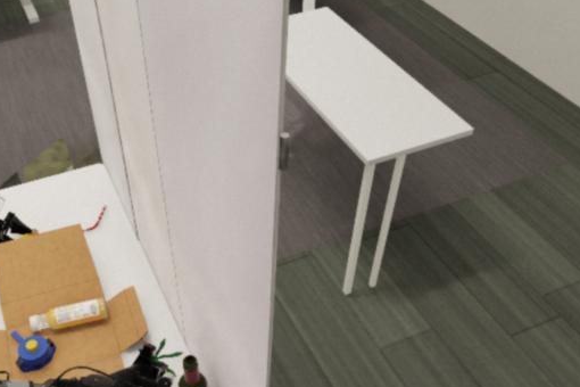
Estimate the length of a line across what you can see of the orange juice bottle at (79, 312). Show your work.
Actual span ≈ 17.0 cm
Edges: (37, 322), (105, 307)
Span in the image = √((105 - 37)² + (322 - 307)²) = 70 px
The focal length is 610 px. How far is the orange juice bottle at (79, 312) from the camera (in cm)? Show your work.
Depth = focal length · actual span / span in the image = 610 · 17.0 / 70 = 148.1 cm
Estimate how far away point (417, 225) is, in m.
2.839
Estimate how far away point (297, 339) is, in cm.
243.0
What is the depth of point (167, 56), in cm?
82.7
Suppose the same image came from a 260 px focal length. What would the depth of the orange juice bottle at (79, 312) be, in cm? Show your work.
Depth = focal length · actual span / span in the image = 260 · 17.0 / 70 = 63.1 cm
